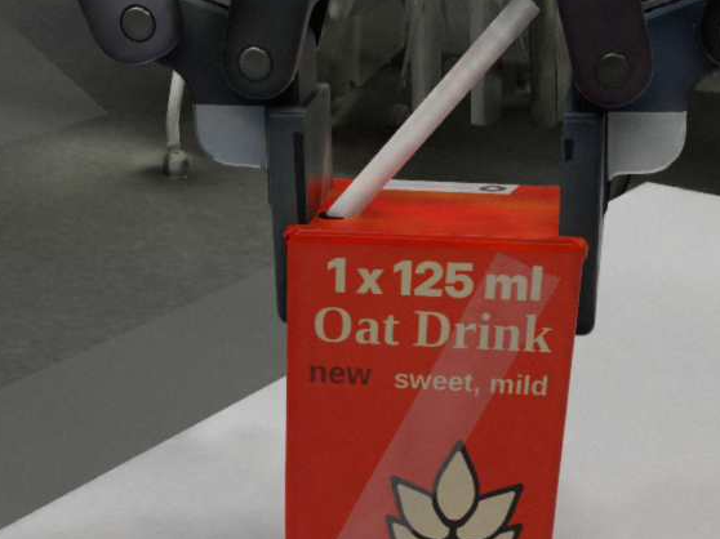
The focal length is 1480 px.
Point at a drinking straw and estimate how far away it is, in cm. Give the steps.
Pixel: (479, 58)
Endpoints: (341, 216), (530, 0)
Size in pixels = √((530 - 341)² + (216 - 0)²) = 287 px
Real size ≈ 4.6 cm
Distance from the camera = focal length · real size / size in pixels = 1480 · 4.6 / 287 = 23.7 cm
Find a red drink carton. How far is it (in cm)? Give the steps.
Pixel: (487, 339)
Endpoints: (286, 416), (563, 439)
Size in pixels = √((563 - 286)² + (439 - 416)²) = 278 px
Real size ≈ 4.8 cm
Distance from the camera = focal length · real size / size in pixels = 1480 · 4.8 / 278 = 25.6 cm
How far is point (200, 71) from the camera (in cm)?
23.6
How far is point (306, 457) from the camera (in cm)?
25.8
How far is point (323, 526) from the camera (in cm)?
26.4
